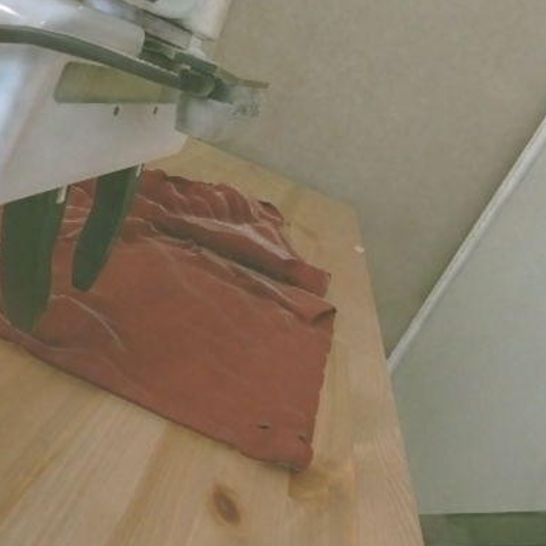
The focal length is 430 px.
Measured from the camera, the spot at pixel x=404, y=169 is 1063mm away.
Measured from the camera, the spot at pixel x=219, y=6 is 181mm away.
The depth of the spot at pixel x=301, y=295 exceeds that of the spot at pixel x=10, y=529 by 297mm.
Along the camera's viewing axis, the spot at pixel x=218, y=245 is 489mm out.
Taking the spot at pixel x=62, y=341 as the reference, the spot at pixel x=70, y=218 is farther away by 135mm.
